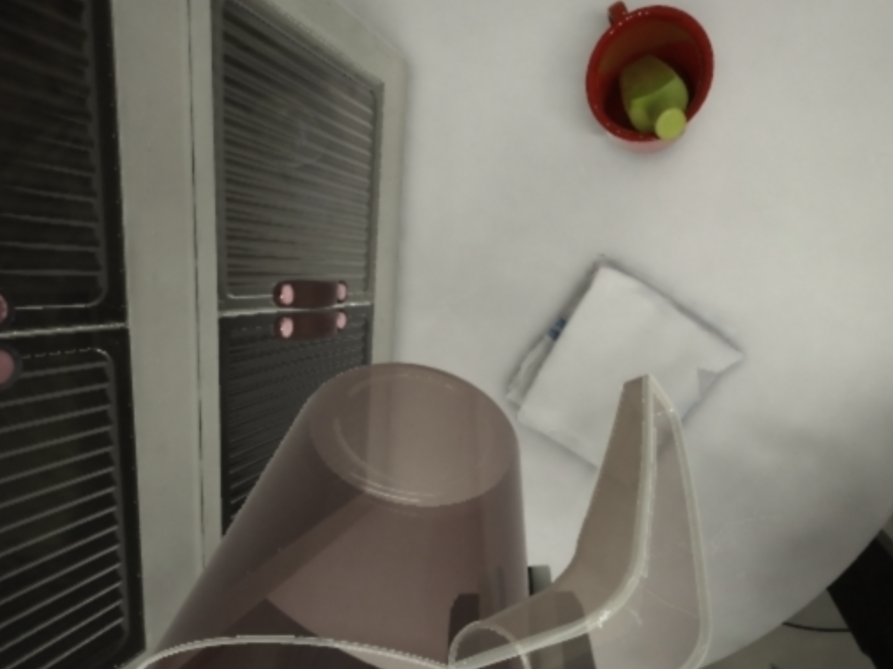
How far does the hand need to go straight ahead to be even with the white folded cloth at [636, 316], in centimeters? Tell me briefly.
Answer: 37.9 cm.
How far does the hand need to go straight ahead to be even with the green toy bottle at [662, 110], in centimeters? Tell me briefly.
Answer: 31.1 cm.
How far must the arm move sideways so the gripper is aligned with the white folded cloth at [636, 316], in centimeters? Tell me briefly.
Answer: Estimate: 12.0 cm right.
